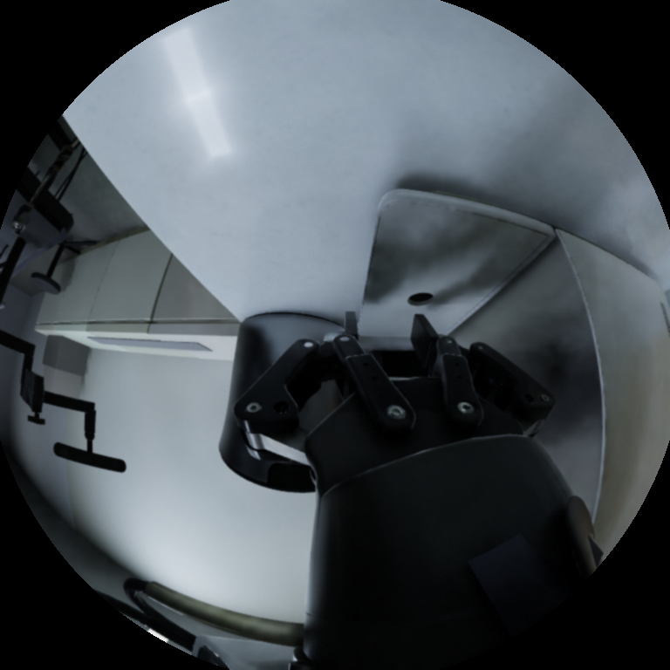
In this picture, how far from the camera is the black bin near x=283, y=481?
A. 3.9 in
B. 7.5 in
B. 7.5 in
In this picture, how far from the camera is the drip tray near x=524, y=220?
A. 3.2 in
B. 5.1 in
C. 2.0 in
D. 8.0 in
A. 3.2 in
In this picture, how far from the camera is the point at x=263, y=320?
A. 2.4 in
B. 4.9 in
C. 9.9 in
C. 9.9 in
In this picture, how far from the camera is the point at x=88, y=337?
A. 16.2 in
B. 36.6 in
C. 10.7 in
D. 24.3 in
B. 36.6 in
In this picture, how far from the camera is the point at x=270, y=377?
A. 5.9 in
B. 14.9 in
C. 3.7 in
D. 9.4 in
C. 3.7 in
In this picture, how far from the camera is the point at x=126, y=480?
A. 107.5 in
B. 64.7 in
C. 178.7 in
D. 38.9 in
D. 38.9 in
